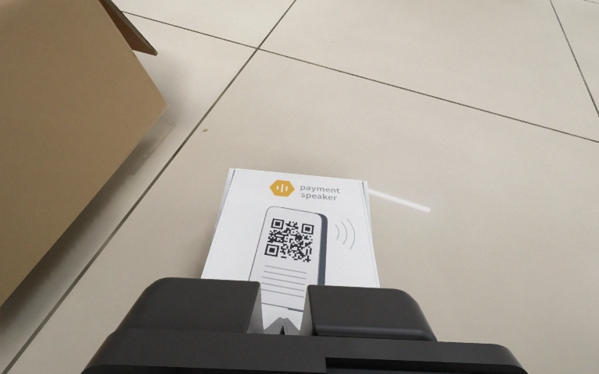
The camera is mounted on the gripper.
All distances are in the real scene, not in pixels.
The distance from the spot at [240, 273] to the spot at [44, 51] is 24.2 centimeters.
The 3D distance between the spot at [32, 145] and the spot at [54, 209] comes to 5.7 centimeters.
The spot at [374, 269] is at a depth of 18.3 centimeters.
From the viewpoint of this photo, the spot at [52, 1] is 21.7 centimeters away.
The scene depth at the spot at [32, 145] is 21.5 centimeters.
